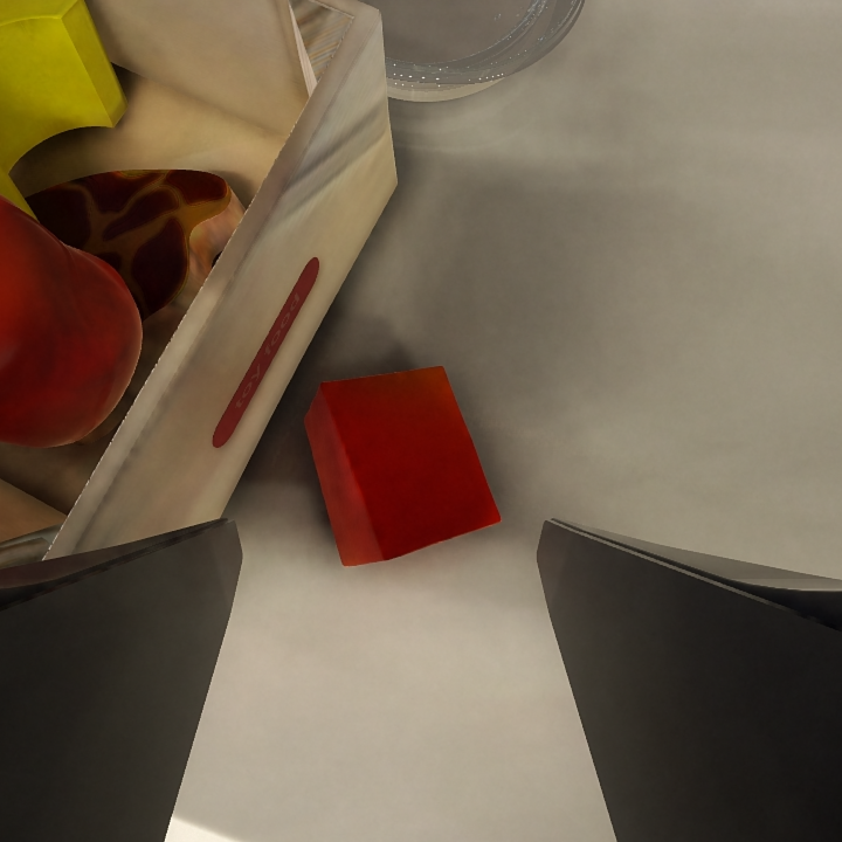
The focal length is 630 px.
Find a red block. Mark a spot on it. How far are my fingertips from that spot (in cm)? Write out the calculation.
Where the fingertips would meet: at (389, 536), depth ≈ 12.5 cm
Red block: at (392, 474), depth ≈ 13.7 cm
Forward = object depth - fingertip depth = 13.7 - 12.5 = 1.2 cm
Right of the fingertips ≈ 0.1 cm
Down from the fingertips ≈ -1.1 cm
Straight-line distance = √(forward² + right² + down²) = √(1.2² + 0.1² + (-1.1)²) = 1.6 cm
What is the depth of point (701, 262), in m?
0.176
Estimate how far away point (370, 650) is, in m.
0.165
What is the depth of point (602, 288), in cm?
17.6
